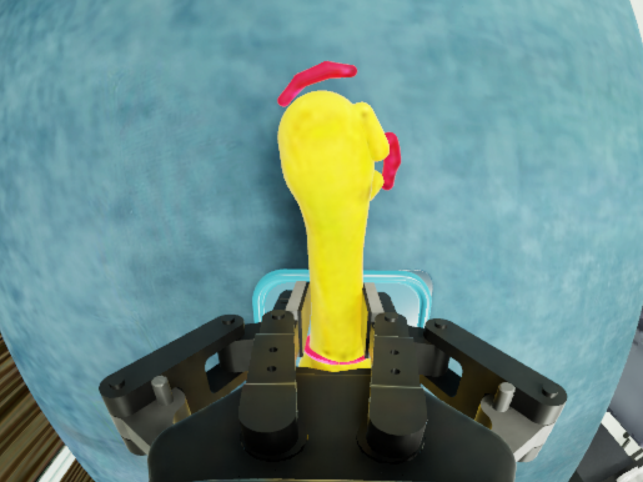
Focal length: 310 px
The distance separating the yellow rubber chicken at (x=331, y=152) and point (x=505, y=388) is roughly 9.8 centimeters.
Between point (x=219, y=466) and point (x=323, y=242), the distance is 9.8 centimeters.
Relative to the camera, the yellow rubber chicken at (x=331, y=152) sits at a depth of 11.4 centimeters.
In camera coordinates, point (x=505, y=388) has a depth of 6.7 centimeters.
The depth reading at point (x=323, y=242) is 13.3 centimeters.
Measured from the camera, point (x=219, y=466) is 4.8 centimeters away.
